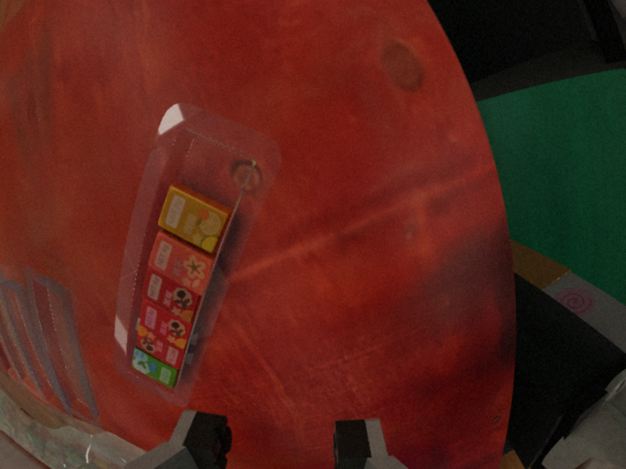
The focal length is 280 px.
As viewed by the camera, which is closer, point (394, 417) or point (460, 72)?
point (460, 72)

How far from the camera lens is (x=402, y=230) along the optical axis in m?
0.10

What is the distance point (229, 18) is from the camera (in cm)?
7.9

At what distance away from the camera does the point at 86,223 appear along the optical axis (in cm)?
10.0

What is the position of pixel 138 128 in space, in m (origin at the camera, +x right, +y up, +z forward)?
(-0.070, 0.043, 0.090)

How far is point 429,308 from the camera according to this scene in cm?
11.0

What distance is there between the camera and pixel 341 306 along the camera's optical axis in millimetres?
109

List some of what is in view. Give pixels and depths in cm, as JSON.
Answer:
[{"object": "red packet", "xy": [161, 325], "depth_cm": 10.3}, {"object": "clear plastic tray", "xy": [198, 159], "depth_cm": 9.3}, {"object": "yellow packet", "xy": [202, 222], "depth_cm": 9.1}, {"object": "green packet", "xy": [140, 357], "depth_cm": 10.9}]

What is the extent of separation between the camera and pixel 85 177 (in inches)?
3.70

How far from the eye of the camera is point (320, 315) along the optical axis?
0.11m

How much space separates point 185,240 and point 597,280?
174.0 centimetres

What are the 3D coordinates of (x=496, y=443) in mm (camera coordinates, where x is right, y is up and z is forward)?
(157, -178, 150)

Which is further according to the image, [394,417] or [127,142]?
[394,417]

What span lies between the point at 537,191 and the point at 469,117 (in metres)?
1.02

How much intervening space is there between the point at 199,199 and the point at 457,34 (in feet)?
0.99

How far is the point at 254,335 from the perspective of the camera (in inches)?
4.46

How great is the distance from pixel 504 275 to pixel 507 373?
74mm
